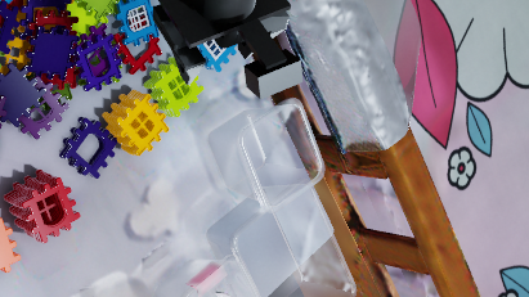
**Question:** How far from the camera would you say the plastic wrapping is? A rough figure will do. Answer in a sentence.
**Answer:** From the lens, the plastic wrapping is about 4 feet away.

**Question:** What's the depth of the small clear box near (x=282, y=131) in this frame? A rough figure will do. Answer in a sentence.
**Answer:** From where the picture was taken, the small clear box near (x=282, y=131) is about 4 feet away.

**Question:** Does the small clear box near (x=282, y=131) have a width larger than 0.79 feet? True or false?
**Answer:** False

